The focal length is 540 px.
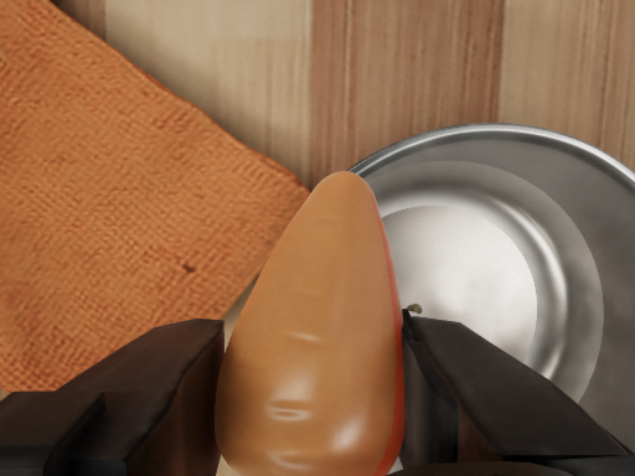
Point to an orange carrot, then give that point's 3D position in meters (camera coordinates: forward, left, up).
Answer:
(328, 269), at (0.084, -0.002, -0.005)

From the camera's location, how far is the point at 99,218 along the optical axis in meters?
0.156

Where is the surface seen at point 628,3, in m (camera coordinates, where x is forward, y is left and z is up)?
(0.173, -0.099, 0.075)

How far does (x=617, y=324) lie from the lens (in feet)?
0.539

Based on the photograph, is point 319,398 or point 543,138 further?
point 543,138

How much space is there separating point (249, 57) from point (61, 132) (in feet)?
0.191

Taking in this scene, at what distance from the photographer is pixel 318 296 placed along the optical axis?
0.271 feet

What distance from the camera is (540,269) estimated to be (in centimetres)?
18.0

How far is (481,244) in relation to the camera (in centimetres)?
17.8

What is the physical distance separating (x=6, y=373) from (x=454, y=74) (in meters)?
0.161

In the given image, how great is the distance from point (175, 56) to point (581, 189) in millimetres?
121

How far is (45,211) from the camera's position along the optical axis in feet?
0.506

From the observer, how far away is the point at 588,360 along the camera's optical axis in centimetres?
17.4

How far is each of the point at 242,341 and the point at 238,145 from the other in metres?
0.084

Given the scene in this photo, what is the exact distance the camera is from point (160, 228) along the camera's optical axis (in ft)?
0.518

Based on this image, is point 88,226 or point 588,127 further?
point 588,127

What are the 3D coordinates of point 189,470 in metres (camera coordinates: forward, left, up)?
(0.072, 0.017, -0.031)
